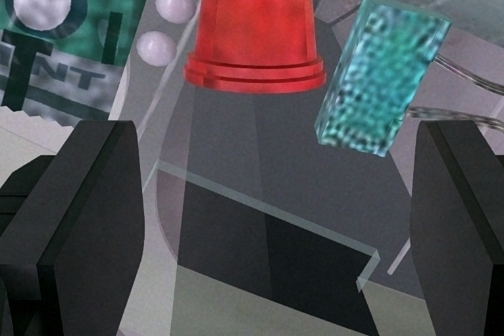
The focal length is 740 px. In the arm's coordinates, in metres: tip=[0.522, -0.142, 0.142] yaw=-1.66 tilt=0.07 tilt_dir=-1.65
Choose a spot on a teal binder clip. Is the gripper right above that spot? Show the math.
Teal binder clip: at (397, 54)
Where the gripper would land: (261, 85)
Offset right in the picture: about 0.031 m
Offset up in the picture: about -0.002 m
Picture right, in the arm's axes = (cos(yaw), sin(yaw)) = (cos(-1.66), sin(-1.66)) = (-0.089, -0.996)
Picture up, in the arm's axes = (-sin(yaw), cos(yaw)) = (0.996, -0.089)
Move = offset right * picture right + offset up * picture up = 0.031 * (-0.089, -0.996) + (-0.002) * (0.996, -0.089) = (-0.005, -0.031) m
New position = tip + move = (0.522, -0.142) + (-0.005, -0.031) = (0.517, -0.173) m
Distance to move = sqrt((-0.005)^2 + (-0.031)^2) = 0.031 m
Lined up (within 0.02 m)? 0.031 >= 0.02, so no
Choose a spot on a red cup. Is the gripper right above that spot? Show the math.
Red cup: at (240, 48)
Where the gripper would land: (261, 85)
Offset right in the picture: about -0.004 m
Offset up in the picture: about 0.006 m
Picture right, in the arm's axes = (cos(yaw), sin(yaw)) = (cos(-1.66), sin(-1.66)) = (-0.089, -0.996)
Picture up, in the arm's axes = (-sin(yaw), cos(yaw)) = (0.996, -0.089)
Move = offset right * picture right + offset up * picture up = -0.004 * (-0.089, -0.996) + 0.006 * (0.996, -0.089) = (0.006, 0.003) m
New position = tip + move = (0.522, -0.142) + (0.006, 0.003) = (0.528, -0.139) m
Distance to move = sqrt(0.006^2 + 0.003^2) = 0.007 m
Lined up (within 0.02 m)? 0.007 < 0.02, so yes
